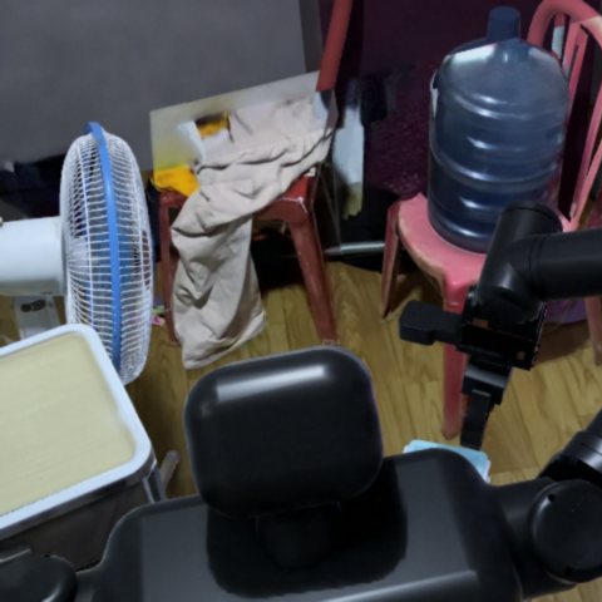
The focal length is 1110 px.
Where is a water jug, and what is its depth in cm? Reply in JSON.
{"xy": [503, 131], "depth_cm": 210.0}
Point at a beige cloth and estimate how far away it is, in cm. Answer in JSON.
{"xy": [220, 299], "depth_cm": 260.5}
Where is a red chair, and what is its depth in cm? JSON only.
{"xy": [299, 191], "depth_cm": 245.1}
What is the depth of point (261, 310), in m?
2.73
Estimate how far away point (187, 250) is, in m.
2.49
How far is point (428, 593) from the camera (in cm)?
85.6
